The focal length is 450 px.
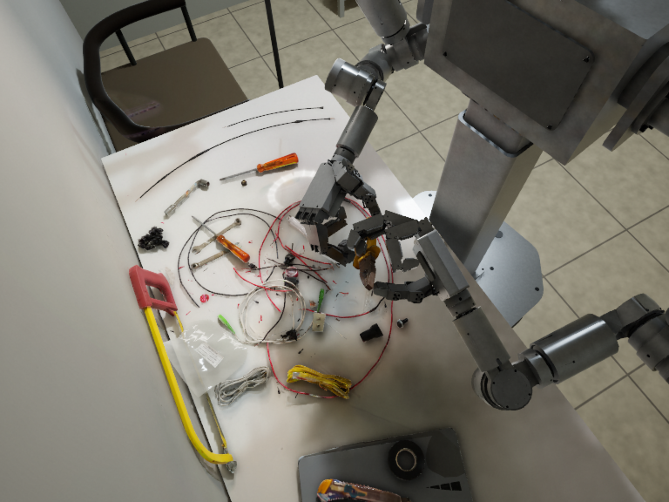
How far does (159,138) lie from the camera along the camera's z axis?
4.154 ft

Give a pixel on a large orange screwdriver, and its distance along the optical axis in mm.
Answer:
(291, 159), 1186 mm

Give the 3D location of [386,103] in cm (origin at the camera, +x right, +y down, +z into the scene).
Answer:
(26.5, -75.6, 232.7)

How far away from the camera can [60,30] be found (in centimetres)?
174.7

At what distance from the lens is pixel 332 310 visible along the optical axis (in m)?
1.009

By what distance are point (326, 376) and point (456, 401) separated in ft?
0.869

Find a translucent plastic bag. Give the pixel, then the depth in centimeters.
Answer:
[217, 354], 95.2 centimeters

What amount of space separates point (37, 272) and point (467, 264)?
99.9cm

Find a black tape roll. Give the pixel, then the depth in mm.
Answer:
(394, 455), 835 mm

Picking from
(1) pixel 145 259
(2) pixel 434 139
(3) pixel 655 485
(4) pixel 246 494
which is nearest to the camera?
(4) pixel 246 494

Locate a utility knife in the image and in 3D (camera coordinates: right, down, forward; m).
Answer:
[327,489], at (-0.013, 0.426, 0.812)

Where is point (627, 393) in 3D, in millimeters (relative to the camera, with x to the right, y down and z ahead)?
(1043, 507, 1616)

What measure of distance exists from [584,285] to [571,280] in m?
0.052

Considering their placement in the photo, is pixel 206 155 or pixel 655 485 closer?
pixel 206 155

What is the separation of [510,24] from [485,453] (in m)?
0.738

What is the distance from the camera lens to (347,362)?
953 mm

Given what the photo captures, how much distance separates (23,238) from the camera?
1.694 feet

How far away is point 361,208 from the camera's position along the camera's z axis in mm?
1136

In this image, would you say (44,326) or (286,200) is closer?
(44,326)

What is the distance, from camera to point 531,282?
1.389 meters

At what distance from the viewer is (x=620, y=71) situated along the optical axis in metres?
0.559
